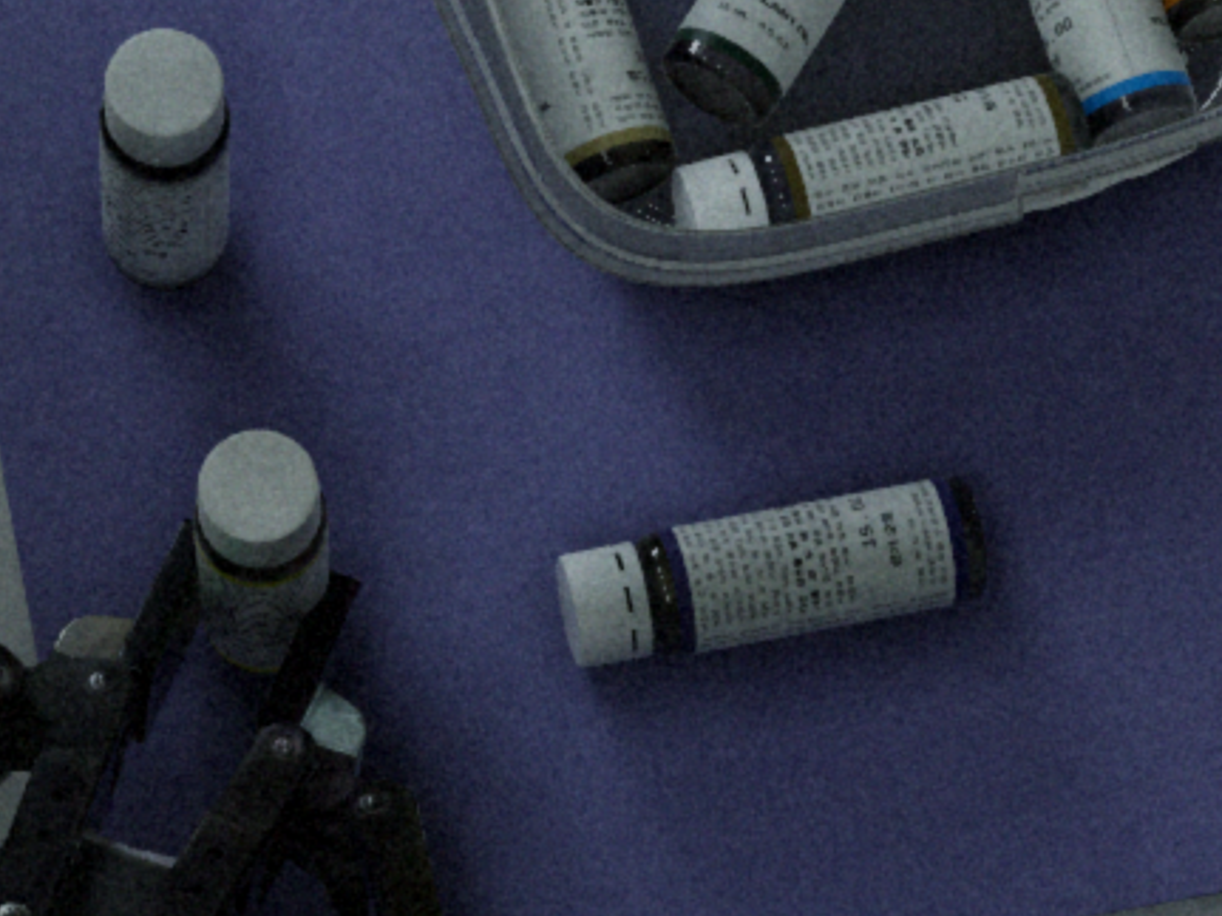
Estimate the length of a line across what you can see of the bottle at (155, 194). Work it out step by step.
Physical size ≈ 2.3 cm
Opposite edges: (102, 194), (229, 194)
Size in pixels = 229 − 102 = 127 px
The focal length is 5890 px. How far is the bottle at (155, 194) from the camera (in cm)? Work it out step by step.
Distance = focal length × physical size ÷ size in pixels = 5890 × 2.3 ÷ 127 = 106.7 cm
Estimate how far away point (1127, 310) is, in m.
1.135
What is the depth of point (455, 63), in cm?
113.7
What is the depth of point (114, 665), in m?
1.051
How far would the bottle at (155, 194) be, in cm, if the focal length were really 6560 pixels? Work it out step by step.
Distance = focal length × physical size ÷ size in pixels = 6560 × 2.3 ÷ 127 = 118.8 cm
